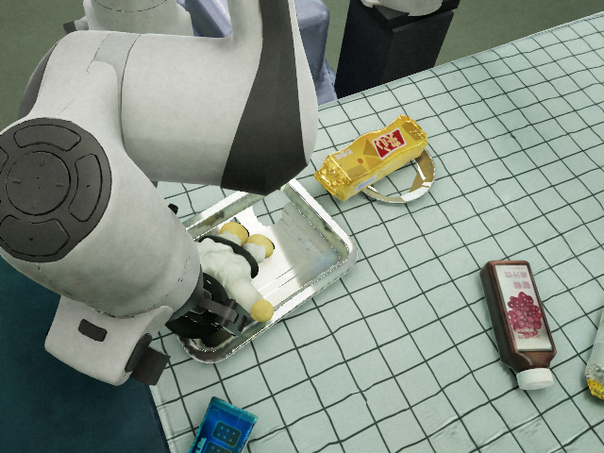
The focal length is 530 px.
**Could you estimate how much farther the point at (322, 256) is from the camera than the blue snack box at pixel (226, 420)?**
16.0cm

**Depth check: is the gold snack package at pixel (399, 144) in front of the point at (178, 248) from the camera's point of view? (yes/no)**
No

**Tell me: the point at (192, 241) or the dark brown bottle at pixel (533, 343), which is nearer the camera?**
The point at (192, 241)

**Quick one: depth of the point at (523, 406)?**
60.8cm

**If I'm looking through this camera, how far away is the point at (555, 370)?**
63.5cm

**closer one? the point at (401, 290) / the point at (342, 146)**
The point at (401, 290)

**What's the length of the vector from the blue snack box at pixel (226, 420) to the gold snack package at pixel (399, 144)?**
42.6cm

